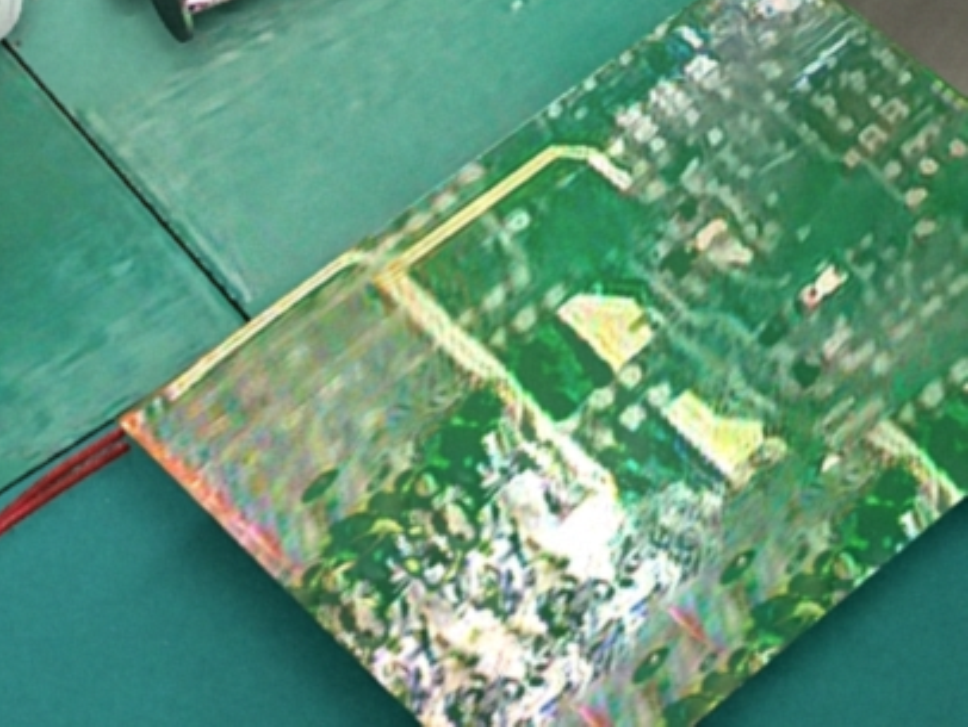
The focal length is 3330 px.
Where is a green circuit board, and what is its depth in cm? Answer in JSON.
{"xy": [604, 394], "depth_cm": 118.2}
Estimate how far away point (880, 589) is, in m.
1.172
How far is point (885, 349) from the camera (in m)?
1.191
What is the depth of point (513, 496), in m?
1.157
